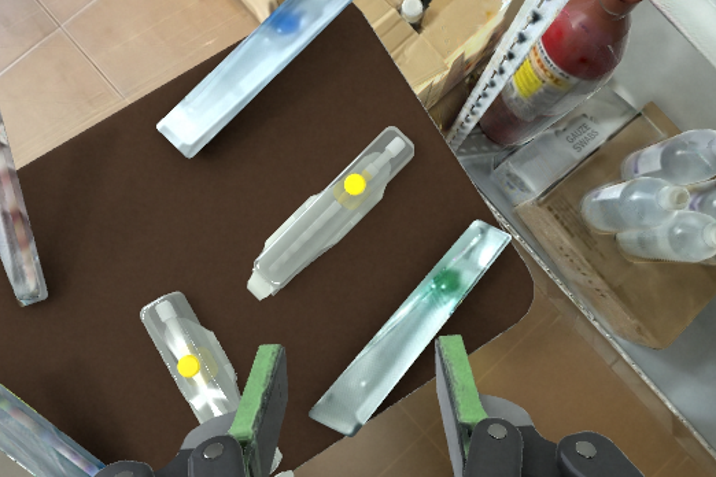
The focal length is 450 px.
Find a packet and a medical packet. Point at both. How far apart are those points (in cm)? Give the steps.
Packet: pixel (443, 283), depth ≈ 24.6 cm
Medical packet: pixel (72, 462), depth ≈ 23.2 cm
Difference across the image ≈ 21.4 cm
Depth difference = 24.6 − 23.2 = 1.4 cm
Straight-line distance = √(difference across the image² + depth difference²) = √(21.4² + 1.4²) = 21.4 cm
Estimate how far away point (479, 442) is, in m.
0.105
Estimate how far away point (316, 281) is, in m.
0.266
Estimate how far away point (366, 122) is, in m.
0.275
